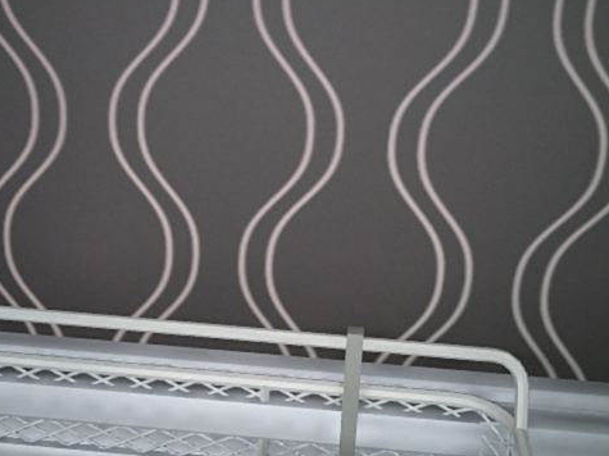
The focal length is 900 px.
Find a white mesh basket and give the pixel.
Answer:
[178, 374]

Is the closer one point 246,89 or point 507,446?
point 507,446

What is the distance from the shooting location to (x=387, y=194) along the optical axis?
262 millimetres

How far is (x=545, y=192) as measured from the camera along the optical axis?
25.9 cm

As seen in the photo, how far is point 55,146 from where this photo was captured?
0.266 m

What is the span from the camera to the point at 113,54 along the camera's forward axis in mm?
256

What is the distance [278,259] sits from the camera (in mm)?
271

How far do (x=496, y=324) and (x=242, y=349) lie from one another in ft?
0.255

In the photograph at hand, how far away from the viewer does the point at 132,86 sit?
0.259m

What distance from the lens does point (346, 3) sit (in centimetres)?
24.7

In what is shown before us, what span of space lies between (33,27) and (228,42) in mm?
57

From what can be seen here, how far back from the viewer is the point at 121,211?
270 millimetres

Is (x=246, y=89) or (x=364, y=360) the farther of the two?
(x=364, y=360)

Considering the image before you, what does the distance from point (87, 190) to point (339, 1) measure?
3.67 inches

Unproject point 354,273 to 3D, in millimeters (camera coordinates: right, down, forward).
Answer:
(15, 14, 270)

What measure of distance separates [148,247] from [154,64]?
0.183 feet

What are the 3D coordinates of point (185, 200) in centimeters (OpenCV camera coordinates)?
(-3.6, -0.8, 26.8)

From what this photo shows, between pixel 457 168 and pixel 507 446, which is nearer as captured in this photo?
pixel 507 446
